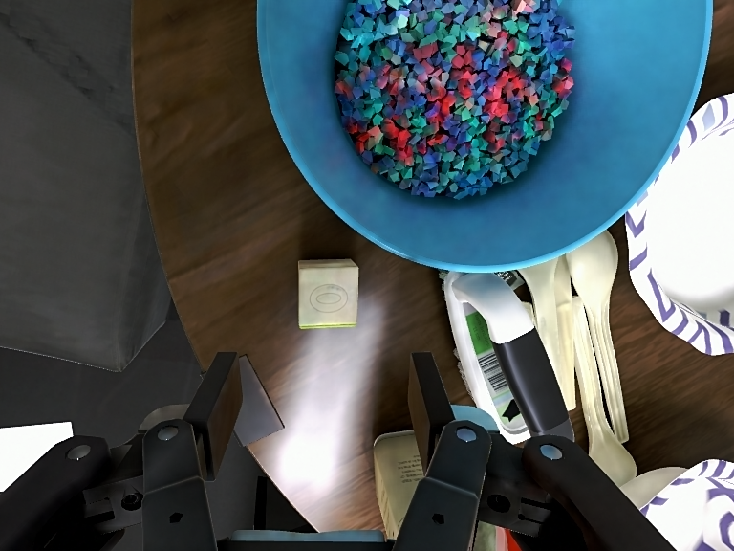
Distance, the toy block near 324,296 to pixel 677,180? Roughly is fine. 9 in
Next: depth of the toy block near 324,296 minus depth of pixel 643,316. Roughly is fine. -3 in
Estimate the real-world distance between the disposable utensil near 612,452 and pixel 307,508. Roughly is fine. 8 in
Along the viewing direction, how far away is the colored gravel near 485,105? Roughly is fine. 8 in
